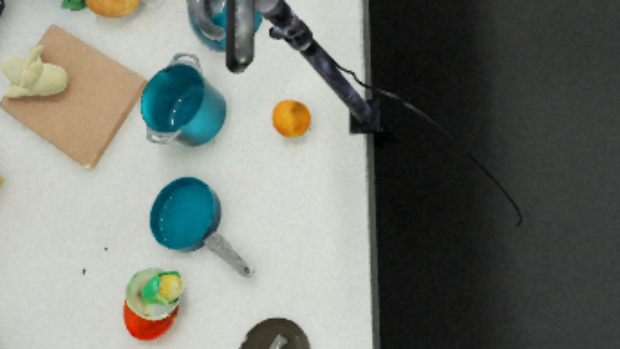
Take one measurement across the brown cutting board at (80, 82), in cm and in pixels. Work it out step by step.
Physical span ≈ 17.2 cm
Edge pixels: (44, 138), (100, 52)
Span in the image = sqrt((100 - 44)^2 + (138 - 52)^2) = 103 px
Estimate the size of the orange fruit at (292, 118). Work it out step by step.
Physical span ≈ 5.8 cm
Edge pixels: (271, 118), (310, 118)
Span in the image = 310 - 271 = 39 px
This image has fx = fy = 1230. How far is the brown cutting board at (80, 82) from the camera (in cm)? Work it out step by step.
Depth = focal length * physical span / span in the image = 1230 * 17.2 / 103 = 205.4 cm
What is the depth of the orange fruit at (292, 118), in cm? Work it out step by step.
Depth = focal length * physical span / span in the image = 1230 * 5.8 / 39 = 182.9 cm
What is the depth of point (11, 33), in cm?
222.2
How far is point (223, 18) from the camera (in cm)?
191.2
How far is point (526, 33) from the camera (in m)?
2.566
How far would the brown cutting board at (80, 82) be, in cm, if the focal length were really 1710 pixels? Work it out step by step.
Depth = focal length * physical span / span in the image = 1710 * 17.2 / 103 = 285.6 cm
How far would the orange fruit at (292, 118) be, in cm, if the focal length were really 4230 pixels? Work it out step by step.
Depth = focal length * physical span / span in the image = 4230 * 5.8 / 39 = 629.1 cm
